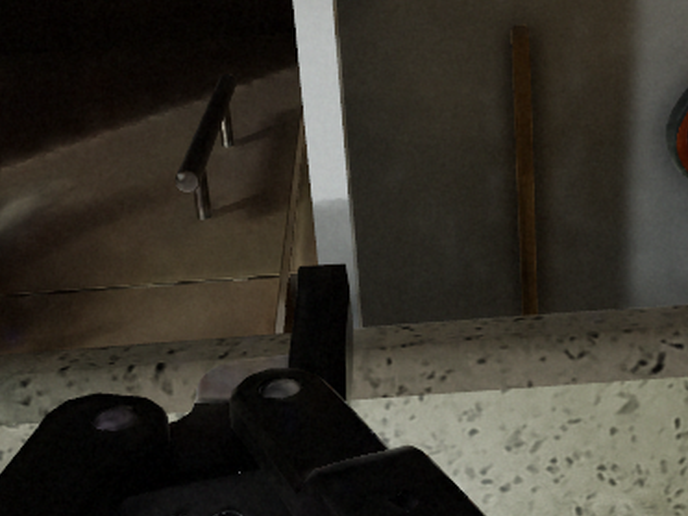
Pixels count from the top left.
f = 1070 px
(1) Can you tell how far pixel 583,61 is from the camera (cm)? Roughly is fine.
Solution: 41 cm
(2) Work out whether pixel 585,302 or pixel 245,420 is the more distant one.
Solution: Pixel 585,302
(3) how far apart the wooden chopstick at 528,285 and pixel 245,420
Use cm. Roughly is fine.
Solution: 34 cm
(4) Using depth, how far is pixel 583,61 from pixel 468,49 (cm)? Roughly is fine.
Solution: 4 cm
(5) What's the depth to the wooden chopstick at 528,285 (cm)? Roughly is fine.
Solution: 44 cm
